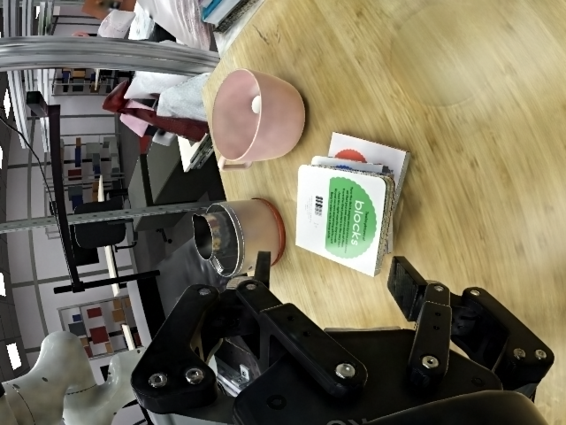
distance from camera to the pink container @ (279, 111): 33.0cm
distance camera to the spot at (241, 351): 60.9cm
measured depth of the spot at (433, 360): 6.7cm
distance from the pink container @ (279, 111) to the spot at (398, 382): 31.4cm
the spot at (340, 243) distance to camera: 26.9cm
